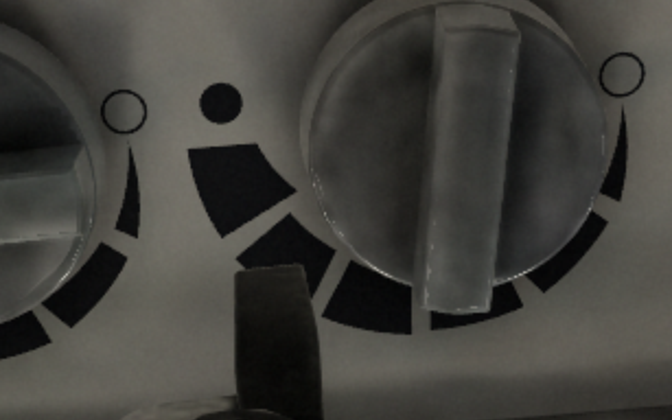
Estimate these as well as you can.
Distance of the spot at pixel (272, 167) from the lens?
22.5 cm

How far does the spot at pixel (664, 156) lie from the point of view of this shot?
22.9 cm

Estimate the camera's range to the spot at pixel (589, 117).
21.2 cm

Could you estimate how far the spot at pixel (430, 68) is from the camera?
20.8 cm

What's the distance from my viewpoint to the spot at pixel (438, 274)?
20.7 cm

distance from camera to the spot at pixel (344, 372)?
23.7 cm

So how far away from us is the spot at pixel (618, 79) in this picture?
22.5 cm

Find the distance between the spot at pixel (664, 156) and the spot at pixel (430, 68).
4.3 cm

